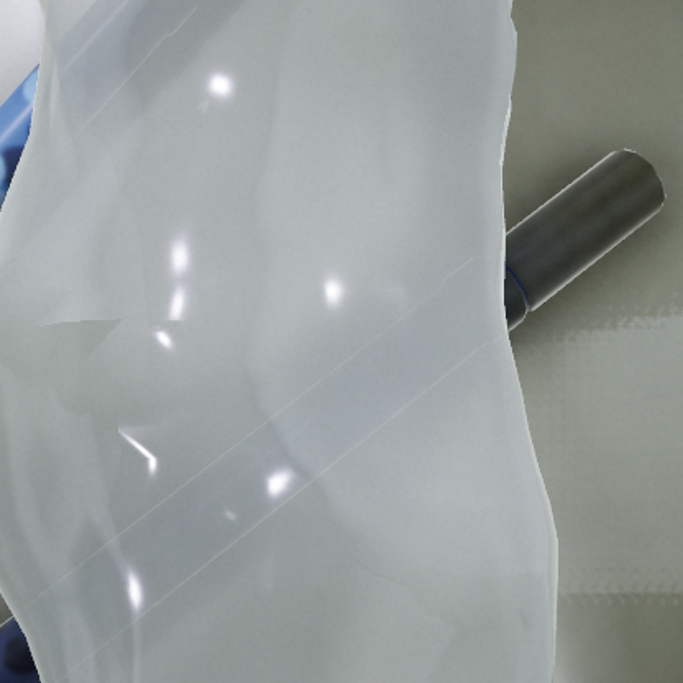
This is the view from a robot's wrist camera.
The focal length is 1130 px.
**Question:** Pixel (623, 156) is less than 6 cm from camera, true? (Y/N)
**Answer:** N.

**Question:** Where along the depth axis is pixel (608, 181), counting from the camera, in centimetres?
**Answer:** Roughly 12.6 cm.

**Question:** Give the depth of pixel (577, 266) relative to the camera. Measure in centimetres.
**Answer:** Roughly 12.4 cm.

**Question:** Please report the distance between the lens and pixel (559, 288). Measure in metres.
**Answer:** Roughly 0.125 m.

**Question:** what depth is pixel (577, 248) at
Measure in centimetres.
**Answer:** Roughly 12.3 cm.

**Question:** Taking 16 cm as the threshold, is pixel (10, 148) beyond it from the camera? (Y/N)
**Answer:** N.

